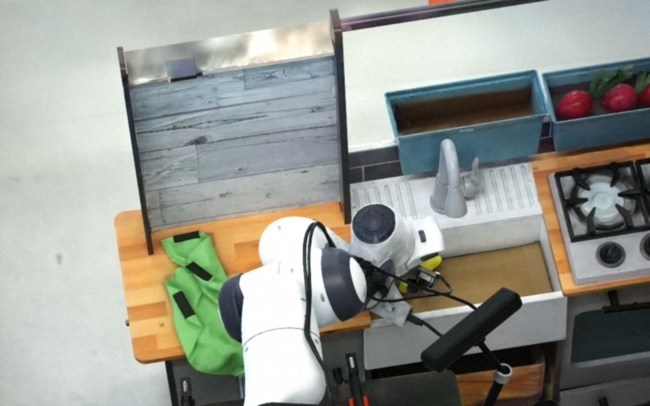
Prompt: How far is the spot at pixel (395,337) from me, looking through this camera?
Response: Depth: 4.33 m.

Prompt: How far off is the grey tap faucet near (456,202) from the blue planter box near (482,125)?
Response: Roughly 0.15 m.

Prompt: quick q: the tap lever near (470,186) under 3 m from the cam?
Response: no

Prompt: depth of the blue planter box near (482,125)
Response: 4.29 m, roughly.

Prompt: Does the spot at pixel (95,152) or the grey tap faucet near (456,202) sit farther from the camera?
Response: The spot at pixel (95,152) is the more distant one.

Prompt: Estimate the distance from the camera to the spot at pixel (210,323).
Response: 4.28 m or so.

